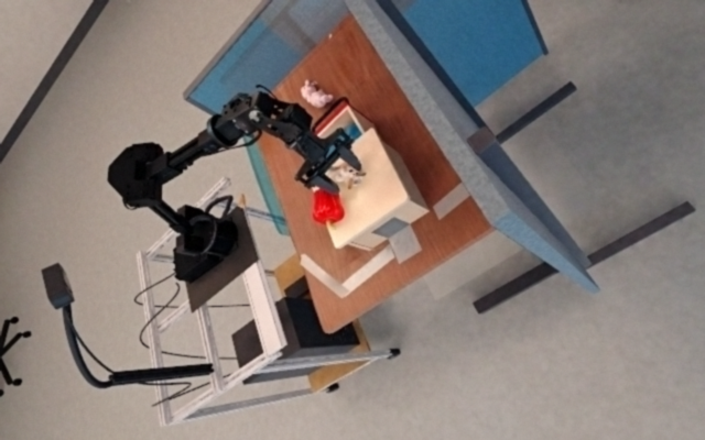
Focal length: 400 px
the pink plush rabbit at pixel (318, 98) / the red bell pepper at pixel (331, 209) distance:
34.5 cm.
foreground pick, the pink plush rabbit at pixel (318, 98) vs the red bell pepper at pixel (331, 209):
The red bell pepper.
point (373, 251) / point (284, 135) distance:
29.3 cm.
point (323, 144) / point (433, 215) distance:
22.8 cm.
